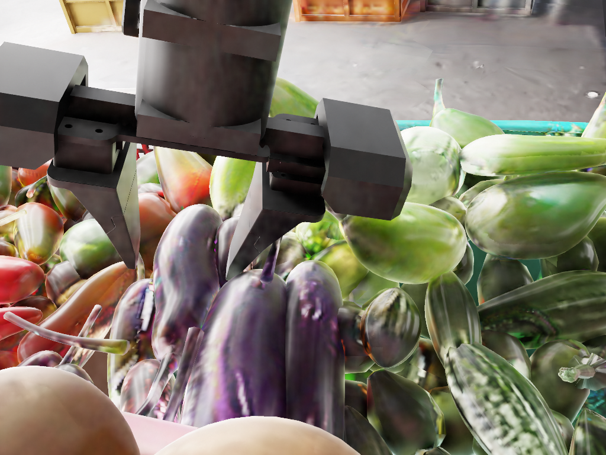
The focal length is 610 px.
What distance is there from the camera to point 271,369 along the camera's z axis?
0.262 m

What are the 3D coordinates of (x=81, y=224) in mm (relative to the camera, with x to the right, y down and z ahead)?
(-155, -2, 429)

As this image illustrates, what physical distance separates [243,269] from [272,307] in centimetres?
3.2

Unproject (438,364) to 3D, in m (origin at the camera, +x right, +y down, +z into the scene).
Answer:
(0.067, 0.068, 0.302)

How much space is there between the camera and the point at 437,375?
30.0 cm

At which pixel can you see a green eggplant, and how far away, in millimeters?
(547, 154), 347 millimeters

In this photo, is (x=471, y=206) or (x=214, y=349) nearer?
(x=214, y=349)

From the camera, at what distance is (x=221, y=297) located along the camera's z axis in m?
0.297

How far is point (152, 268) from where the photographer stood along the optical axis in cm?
43.5

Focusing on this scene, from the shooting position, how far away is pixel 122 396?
0.278 m

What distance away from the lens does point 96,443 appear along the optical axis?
140 millimetres

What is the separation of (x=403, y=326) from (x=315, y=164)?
0.085 m

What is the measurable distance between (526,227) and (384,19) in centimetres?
149.2

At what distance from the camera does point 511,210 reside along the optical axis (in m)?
0.335

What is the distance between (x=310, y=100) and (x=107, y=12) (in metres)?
1.759

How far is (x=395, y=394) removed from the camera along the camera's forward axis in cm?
27.9

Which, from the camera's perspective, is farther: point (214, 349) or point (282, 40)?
point (214, 349)

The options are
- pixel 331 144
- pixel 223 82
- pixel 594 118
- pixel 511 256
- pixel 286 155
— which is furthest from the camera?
pixel 594 118
